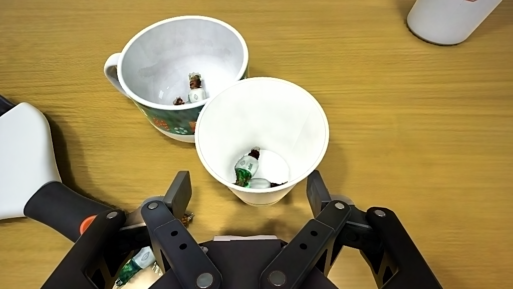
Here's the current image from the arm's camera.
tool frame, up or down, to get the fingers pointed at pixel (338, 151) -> In the gripper frame, the vertical direction toward pixel (338, 151) is down.
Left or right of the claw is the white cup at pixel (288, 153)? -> Right, that's it.
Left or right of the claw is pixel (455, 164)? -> Right, that's it.
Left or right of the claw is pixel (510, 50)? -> Right, that's it.
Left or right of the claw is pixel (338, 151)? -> Right, that's it.
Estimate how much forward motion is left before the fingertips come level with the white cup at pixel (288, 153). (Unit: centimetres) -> 5.5 cm in the pointing direction.
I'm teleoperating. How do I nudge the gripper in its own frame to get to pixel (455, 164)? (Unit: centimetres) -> Move the gripper 22.6 cm to the right, 2.9 cm down and 6.8 cm forward.
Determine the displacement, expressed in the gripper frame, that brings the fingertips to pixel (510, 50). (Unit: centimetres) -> In the gripper's frame, the offset from the fingertips to pixel (510, 50) is 37.8 cm to the right, 8.4 cm up and 20.5 cm forward.
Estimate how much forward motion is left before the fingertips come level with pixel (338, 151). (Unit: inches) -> Something like 3.2 in.
